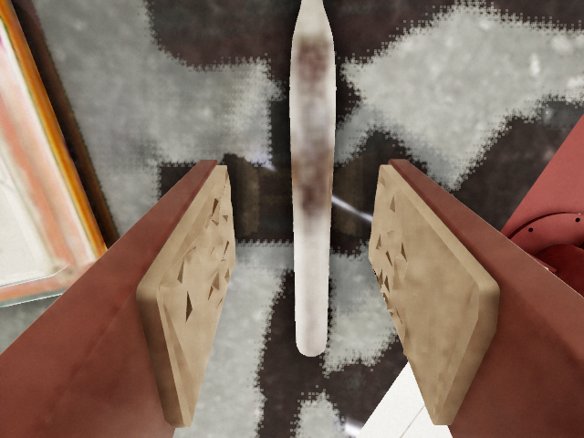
- side offset from the gripper to the surface at 321,88 (centimetres; count right as positive): 0.4
- claw tip to the surface at 311,13 distance (centimetres): 3.9
- gripper-frame vertical shift to the surface at 321,88 (centimetres; count up as positive): 2.5
- the surface at 321,88 depth estimate (centimetres): 6.3
- claw alignment to the surface at 25,88 (centimetres; positive means right and up): [-5.7, 2.4]
